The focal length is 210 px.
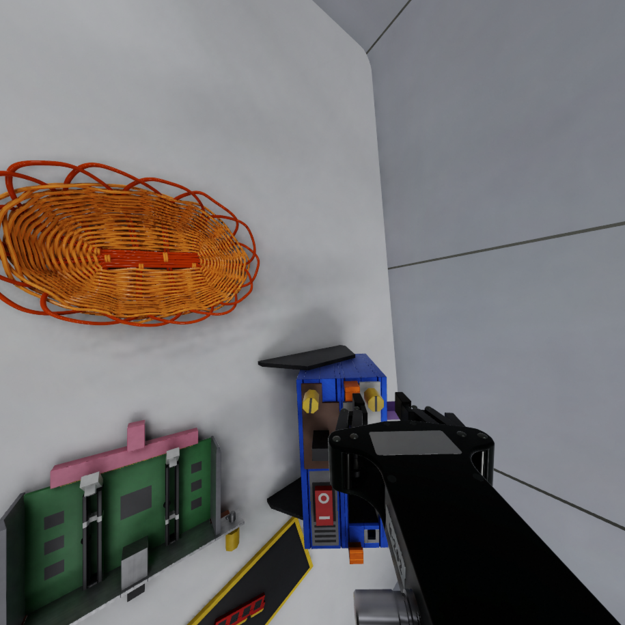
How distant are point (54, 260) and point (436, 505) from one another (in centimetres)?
28.8

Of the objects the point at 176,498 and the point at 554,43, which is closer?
the point at 176,498

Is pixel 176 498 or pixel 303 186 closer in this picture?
pixel 176 498

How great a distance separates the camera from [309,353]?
0.994 ft

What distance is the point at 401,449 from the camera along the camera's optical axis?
96mm

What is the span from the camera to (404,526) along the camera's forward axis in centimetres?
6.0

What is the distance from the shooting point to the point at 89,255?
0.614 feet

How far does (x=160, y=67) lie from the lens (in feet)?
0.75

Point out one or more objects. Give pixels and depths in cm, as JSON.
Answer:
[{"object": "mat", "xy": [290, 555], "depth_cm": 28.5}, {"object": "pink t-shaped bar", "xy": [123, 456], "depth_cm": 18.6}, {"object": "orange basket", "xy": [52, 280], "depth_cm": 17.1}, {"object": "blue box", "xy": [317, 500], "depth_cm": 19.7}]

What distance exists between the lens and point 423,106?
37.4 centimetres

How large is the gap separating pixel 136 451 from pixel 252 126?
380 millimetres

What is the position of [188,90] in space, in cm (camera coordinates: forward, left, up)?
(24.3, 12.5, 22.3)

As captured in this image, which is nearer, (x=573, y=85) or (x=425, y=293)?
(x=573, y=85)

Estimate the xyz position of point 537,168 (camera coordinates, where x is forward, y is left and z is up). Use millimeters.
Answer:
(273, -300, 184)

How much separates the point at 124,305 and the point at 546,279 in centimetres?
49.8

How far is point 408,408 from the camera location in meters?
0.15

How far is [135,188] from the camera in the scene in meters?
0.19

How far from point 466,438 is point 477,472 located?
2.6cm
